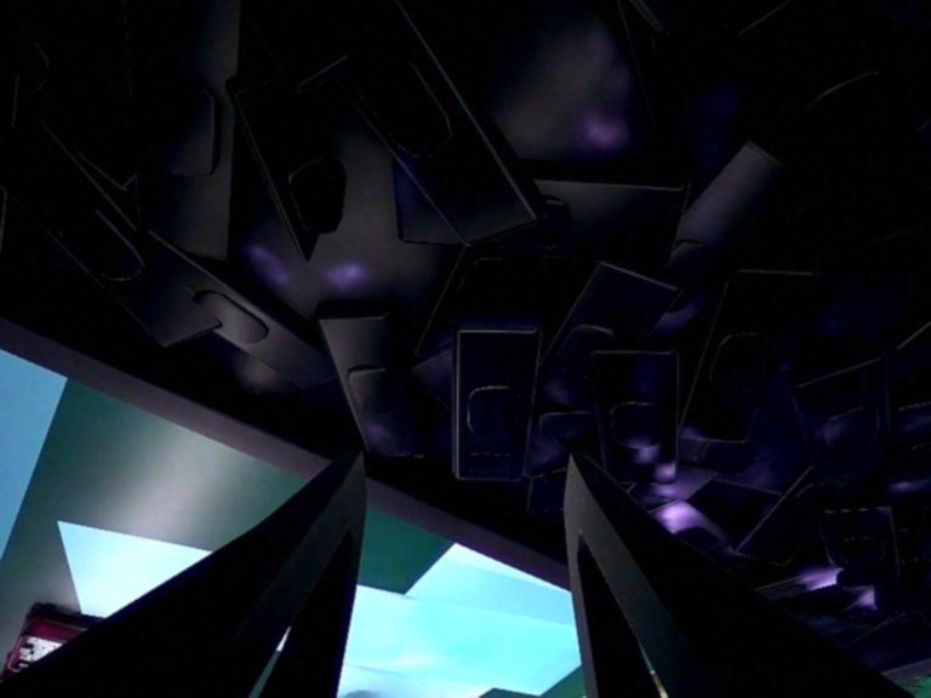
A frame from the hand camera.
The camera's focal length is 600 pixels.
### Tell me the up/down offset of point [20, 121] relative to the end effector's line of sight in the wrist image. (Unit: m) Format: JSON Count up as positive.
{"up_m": 0.064}

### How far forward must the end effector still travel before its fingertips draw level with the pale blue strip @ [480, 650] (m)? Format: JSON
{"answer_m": 0.096}

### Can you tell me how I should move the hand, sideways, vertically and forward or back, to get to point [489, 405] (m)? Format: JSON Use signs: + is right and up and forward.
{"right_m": 0.004, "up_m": 0.012, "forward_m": 0.007}

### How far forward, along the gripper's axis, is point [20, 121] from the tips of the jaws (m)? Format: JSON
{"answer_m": 0.006}

